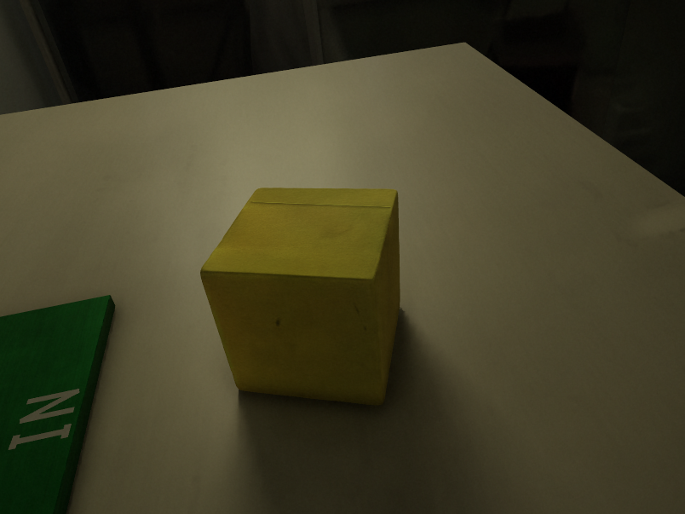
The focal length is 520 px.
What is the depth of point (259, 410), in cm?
20.2
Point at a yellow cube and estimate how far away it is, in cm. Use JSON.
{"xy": [273, 290], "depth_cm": 17.3}
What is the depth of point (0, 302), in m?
0.282
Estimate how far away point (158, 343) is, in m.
0.240
